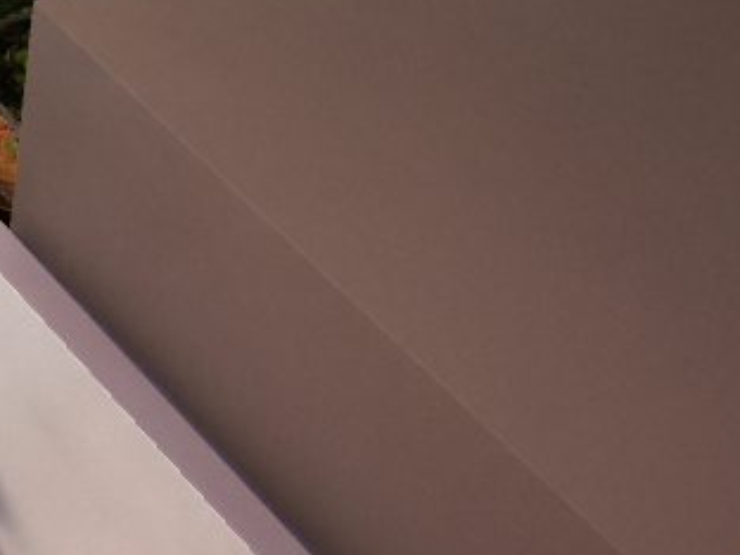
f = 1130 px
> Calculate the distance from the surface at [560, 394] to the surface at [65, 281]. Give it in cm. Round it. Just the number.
46
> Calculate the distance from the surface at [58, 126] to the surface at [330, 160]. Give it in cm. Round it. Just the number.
23
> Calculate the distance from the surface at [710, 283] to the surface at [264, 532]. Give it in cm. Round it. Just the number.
38
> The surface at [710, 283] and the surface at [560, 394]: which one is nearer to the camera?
surface at [560, 394]
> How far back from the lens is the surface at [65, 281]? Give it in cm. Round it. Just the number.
98
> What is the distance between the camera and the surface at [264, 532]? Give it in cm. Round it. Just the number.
88
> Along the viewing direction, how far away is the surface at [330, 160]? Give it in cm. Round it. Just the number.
81
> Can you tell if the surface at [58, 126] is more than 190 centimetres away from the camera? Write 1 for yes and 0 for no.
0
